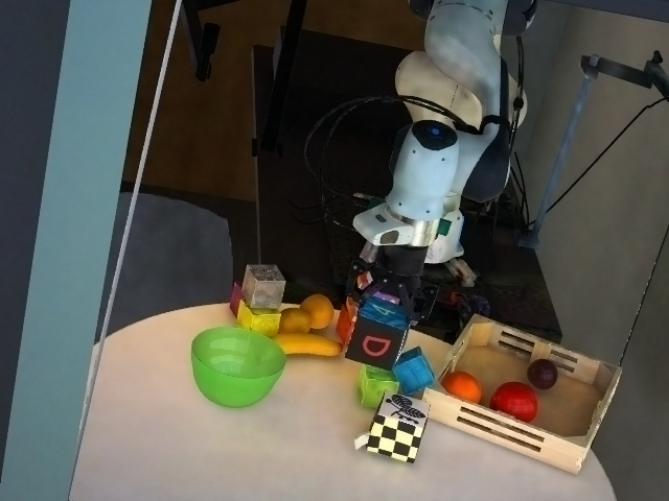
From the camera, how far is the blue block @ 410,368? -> 2.84 meters
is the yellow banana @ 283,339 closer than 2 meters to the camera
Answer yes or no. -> no
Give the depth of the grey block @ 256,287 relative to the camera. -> 2.93 meters
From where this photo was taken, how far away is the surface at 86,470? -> 2.55 meters
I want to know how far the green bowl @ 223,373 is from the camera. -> 2.83 meters
